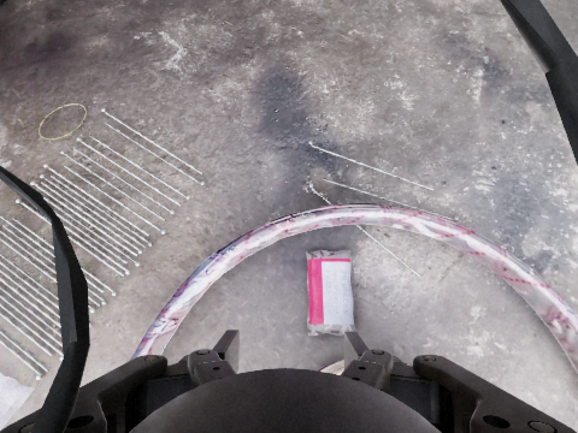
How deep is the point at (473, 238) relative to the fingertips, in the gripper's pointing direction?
Approximately 5.4 inches
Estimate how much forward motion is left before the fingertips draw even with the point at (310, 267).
Approximately 6.7 inches
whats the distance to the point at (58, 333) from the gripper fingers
Approximately 11.4 inches
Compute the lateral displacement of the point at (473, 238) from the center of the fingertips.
7.1 inches to the right
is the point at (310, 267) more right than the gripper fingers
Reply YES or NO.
YES
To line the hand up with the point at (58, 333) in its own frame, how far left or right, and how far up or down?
9.5 inches to the left; 1.4 inches down
